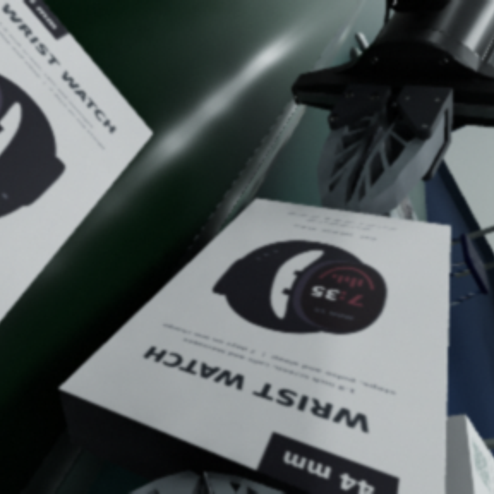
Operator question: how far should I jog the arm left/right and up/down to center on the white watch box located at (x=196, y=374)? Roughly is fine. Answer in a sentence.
To center the white watch box located at (x=196, y=374) on the tool axis, the gripper moves 0 inches left and 1 inch up.
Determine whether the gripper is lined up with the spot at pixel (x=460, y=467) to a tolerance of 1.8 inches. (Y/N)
N
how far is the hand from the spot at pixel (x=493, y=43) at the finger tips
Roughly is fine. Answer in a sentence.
The separation between the fingertips and the spot at pixel (x=493, y=43) measures 11 inches.
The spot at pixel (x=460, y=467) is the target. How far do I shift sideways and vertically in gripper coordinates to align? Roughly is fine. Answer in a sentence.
The in-plane displacement from the gripper axis to the spot at pixel (x=460, y=467) amounts to 4 inches right and 1 inch down.
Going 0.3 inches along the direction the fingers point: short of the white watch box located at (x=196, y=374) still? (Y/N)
Y
